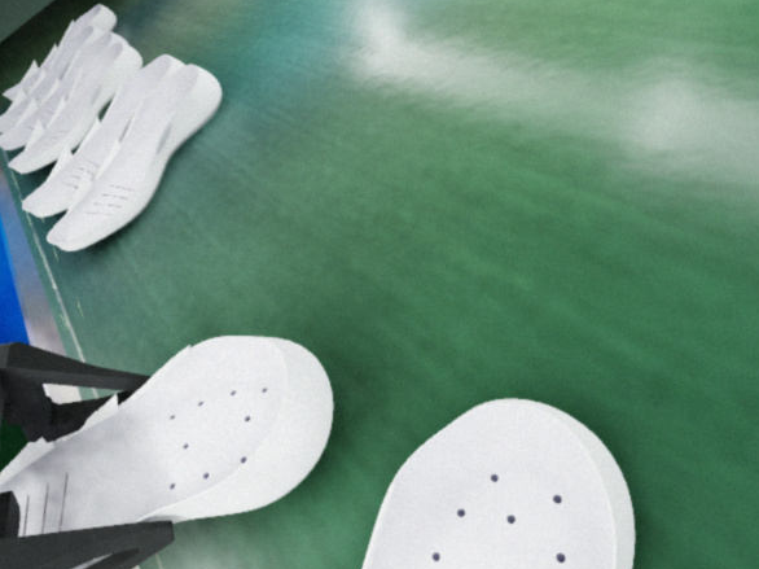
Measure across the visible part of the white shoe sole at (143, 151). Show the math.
Real span ≈ 23.3 cm
Opposite edges: (67, 250), (206, 71)
Apparent span = sqrt((206 - 67)^2 + (250 - 71)^2) = 227 px
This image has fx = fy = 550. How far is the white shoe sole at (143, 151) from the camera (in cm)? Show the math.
Distance = focal length * real span / apparent span = 550 * 23.3 / 227 = 56.5 cm
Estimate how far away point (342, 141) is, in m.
0.444
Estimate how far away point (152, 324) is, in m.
0.410
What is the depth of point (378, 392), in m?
0.285
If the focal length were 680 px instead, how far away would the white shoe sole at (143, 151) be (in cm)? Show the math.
Distance = focal length * real span / apparent span = 680 * 23.3 / 227 = 69.8 cm
